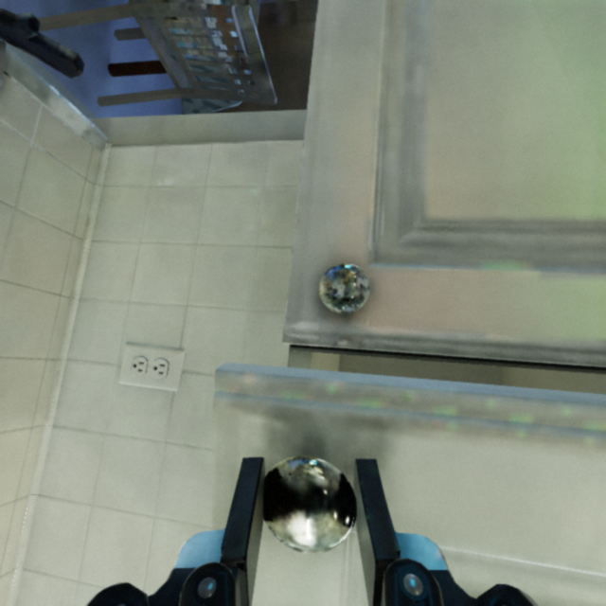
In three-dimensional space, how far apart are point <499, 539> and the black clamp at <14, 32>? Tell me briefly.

Taking depth into account, point <499, 539> and the black clamp at <14, 32> are 28.2 inches apart.

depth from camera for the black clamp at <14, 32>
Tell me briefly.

Measured from the camera, the black clamp at <14, 32> is 18.5 inches away.

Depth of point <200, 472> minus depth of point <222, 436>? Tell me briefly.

Compared with point <222, 436>, point <200, 472> is farther from the lens by 16.3 inches.

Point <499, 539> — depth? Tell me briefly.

Point <499, 539> lies at roughly 5.1 inches from the camera.

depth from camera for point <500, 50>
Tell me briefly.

From where the picture was taken, point <500, 50> is about 10.6 inches away.

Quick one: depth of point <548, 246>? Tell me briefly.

From the viewpoint of this photo, point <548, 246> is 9.6 inches away.

